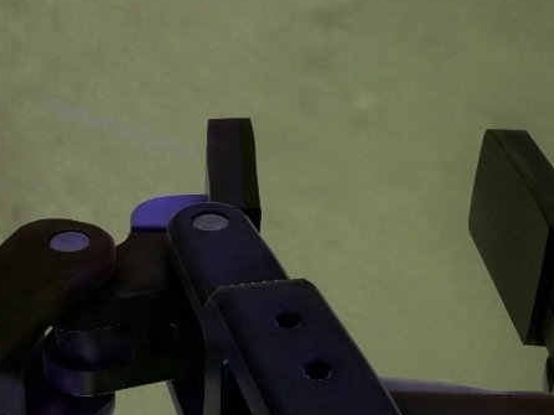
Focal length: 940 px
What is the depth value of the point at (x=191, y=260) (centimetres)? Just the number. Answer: 11.5
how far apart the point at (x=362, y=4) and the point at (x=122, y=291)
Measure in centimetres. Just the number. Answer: 14.1
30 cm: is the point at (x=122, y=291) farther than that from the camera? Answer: No.
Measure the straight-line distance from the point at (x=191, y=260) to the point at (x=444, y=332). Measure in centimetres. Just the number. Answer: 15.9
